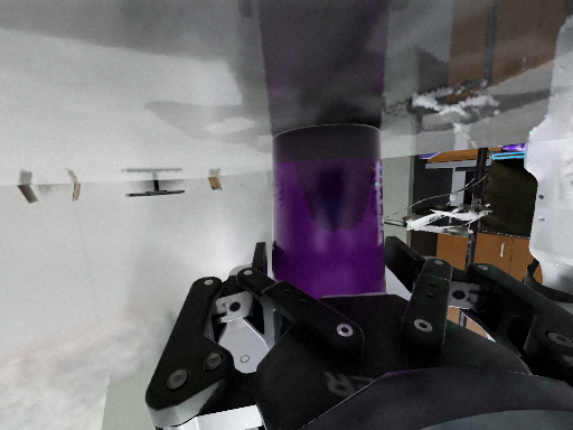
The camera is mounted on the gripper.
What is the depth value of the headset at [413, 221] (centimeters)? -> About 91.1 centimeters
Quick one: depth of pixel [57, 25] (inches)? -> About 1.4 inches
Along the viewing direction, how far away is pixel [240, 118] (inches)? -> About 3.7 inches
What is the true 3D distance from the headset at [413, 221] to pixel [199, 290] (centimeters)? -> About 98.3 centimeters
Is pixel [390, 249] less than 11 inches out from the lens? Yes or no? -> Yes
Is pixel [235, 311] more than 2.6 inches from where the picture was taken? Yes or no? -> Yes
